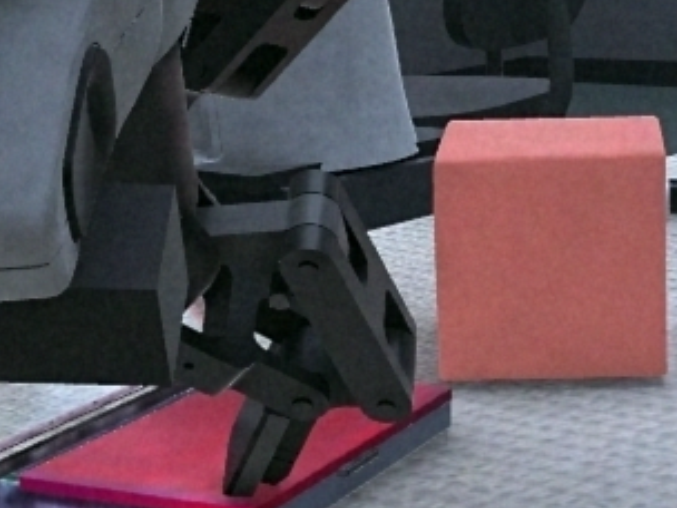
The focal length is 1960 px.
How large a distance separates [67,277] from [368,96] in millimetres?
733

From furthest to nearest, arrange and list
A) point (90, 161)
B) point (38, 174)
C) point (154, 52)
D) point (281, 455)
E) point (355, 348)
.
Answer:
point (281, 455) → point (355, 348) → point (154, 52) → point (90, 161) → point (38, 174)

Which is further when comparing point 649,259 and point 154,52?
point 649,259

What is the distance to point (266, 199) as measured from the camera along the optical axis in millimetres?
1011

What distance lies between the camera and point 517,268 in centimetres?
61.0

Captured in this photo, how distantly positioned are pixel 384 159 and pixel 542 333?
44.1 centimetres

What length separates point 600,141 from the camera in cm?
62.7

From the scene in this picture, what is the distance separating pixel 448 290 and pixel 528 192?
1.55 inches

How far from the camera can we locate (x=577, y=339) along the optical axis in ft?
2.004

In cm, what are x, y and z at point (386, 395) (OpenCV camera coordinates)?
(1.1, 3.2, 44.1)

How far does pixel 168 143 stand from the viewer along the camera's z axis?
1.281 feet

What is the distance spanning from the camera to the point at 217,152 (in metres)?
1.027

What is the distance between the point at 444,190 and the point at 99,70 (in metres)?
0.293

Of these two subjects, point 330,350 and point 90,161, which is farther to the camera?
point 330,350

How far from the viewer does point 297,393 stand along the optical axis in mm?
443

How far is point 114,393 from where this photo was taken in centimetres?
54.2

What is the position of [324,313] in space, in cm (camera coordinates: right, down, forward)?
(-0.3, 1.3, 42.3)
